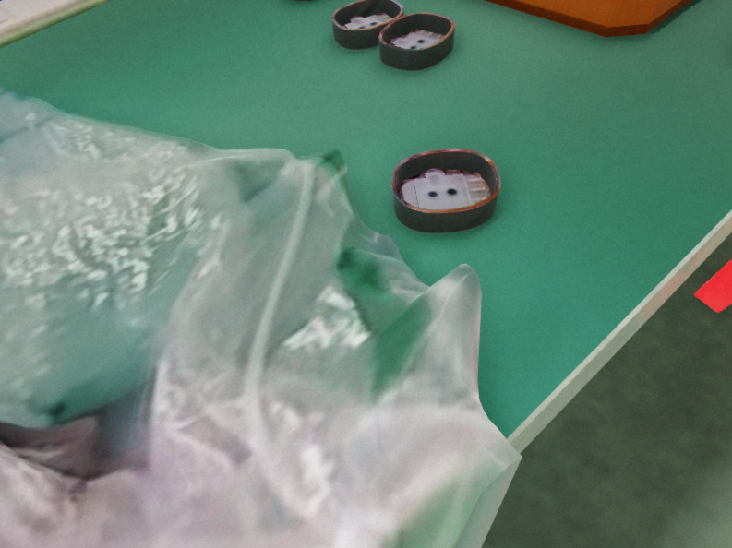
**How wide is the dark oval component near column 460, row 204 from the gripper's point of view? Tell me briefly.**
1.1 inches, roughly.

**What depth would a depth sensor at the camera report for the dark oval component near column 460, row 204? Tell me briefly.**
Maybe 5.2 inches.

